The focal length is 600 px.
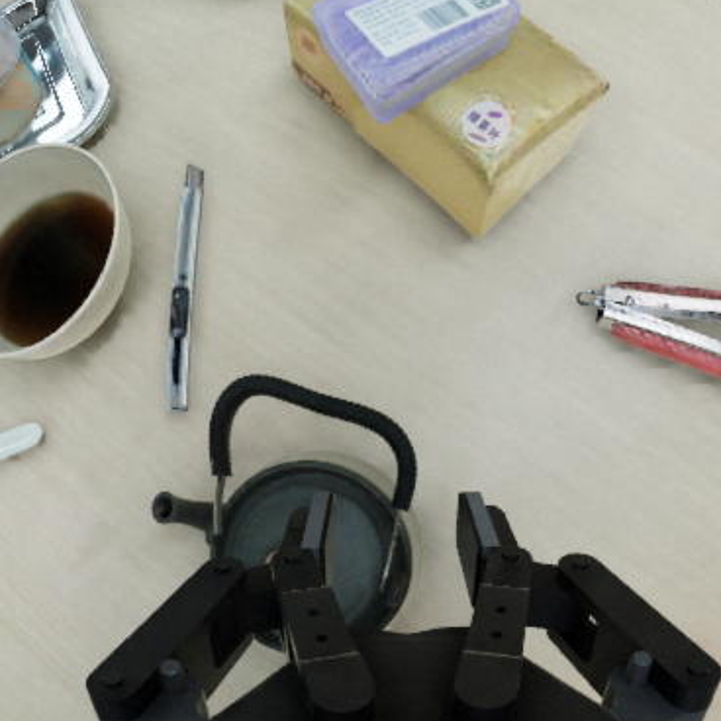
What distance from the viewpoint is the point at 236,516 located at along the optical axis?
0.781 feet

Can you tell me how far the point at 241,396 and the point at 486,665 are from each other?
5.22 inches

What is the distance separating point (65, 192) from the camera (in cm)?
31.4

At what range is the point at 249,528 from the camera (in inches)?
9.18

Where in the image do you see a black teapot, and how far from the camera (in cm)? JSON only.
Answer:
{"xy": [402, 520], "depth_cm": 23.2}

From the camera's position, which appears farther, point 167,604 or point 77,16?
point 77,16

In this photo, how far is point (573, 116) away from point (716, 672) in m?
0.255

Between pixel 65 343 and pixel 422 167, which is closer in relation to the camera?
pixel 65 343

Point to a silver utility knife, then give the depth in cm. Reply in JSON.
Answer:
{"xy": [183, 257], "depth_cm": 31.9}

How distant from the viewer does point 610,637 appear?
124 mm

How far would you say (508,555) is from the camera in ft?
0.496

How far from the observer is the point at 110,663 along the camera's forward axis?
0.111 m

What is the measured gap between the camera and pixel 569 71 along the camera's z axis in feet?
0.872

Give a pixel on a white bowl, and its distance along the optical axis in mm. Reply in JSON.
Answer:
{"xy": [30, 247], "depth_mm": 307}

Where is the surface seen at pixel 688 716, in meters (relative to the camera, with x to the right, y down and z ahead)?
(0.069, 0.076, 0.099)

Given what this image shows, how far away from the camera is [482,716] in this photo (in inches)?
3.67

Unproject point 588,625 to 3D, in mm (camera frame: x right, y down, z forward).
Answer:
(63, 74, 148)

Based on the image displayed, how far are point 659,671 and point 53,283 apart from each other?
0.323 metres

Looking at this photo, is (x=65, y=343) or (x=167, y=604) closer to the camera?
(x=167, y=604)
